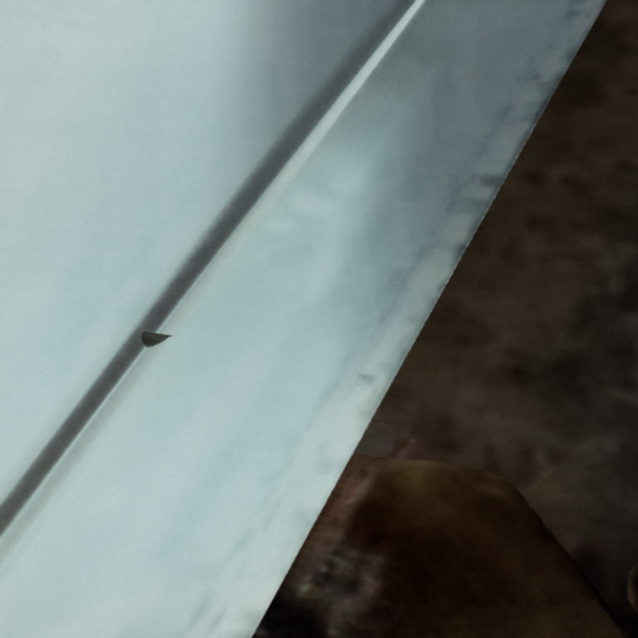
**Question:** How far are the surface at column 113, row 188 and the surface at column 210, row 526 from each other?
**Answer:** Roughly 15.7 cm.

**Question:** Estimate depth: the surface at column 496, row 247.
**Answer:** 91.0 cm, roughly.

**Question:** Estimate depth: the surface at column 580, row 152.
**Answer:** Its depth is about 95.5 cm.

